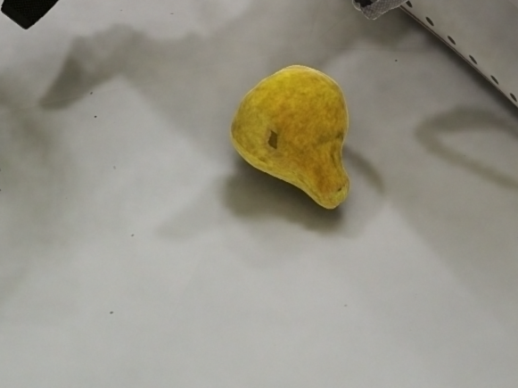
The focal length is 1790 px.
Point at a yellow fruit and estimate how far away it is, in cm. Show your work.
Position in the image: (291, 127)
Edges: (277, 177), (333, 80)
Size in the image = √((333 − 277)² + (177 − 80)²) = 112 px
True size ≈ 7.0 cm
Depth = focal length × true size ÷ size in the image = 1790 × 7.0 ÷ 112 = 111.9 cm
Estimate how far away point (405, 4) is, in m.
1.230
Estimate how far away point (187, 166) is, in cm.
114.1
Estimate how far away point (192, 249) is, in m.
1.095
